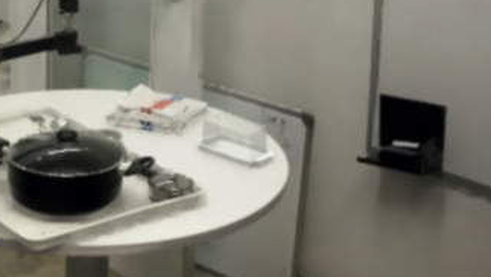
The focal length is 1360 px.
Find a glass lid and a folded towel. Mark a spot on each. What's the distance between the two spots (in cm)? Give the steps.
Glass lid: pixel (88, 159), depth ≈ 275.8 cm
Folded towel: pixel (149, 101), depth ≈ 332.9 cm
Difference in the image plane ≈ 15.3 cm
Depth difference = 332.9 - 275.8 = 57.1 cm
Distance = √(difference in the image plane² + depth difference²) = √(15.3² + 57.1²) = 59.1 cm
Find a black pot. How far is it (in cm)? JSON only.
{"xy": [28, 195], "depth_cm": 274.5}
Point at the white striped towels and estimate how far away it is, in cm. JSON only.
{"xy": [114, 120], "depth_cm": 329.4}
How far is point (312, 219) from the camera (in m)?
3.841
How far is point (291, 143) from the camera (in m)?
3.824
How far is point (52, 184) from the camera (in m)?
2.717
